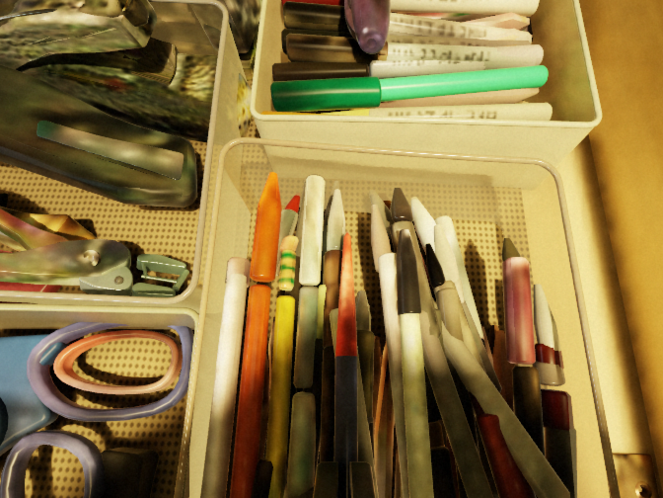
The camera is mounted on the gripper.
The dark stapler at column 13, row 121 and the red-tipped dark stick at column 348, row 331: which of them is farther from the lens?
dark stapler
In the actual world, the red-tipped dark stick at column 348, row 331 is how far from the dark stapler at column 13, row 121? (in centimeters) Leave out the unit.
17.6
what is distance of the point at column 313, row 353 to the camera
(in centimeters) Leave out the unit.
13.7
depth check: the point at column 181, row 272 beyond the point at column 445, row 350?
Yes.
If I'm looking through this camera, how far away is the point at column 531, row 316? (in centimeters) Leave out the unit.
13.5
